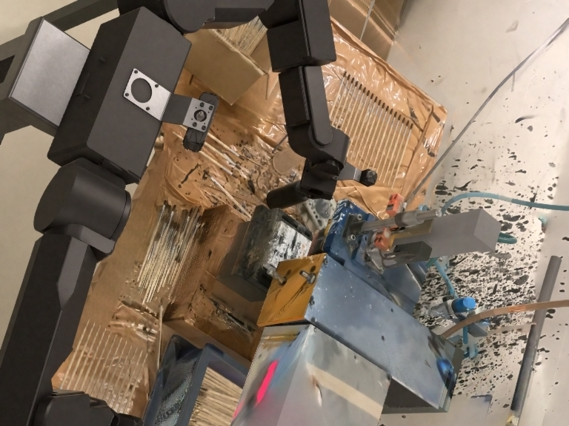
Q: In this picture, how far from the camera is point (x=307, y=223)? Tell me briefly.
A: 9.5 feet.
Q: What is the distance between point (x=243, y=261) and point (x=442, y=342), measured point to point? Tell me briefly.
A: Close to 1.3 feet.
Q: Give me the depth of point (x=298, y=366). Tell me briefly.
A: Its depth is about 7.4 feet.
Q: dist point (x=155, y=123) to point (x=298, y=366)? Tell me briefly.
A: Estimated: 1.5 feet.
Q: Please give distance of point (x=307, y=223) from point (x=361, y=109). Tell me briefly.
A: approx 1.1 feet
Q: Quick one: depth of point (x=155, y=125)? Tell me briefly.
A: Estimated at 7.0 feet.
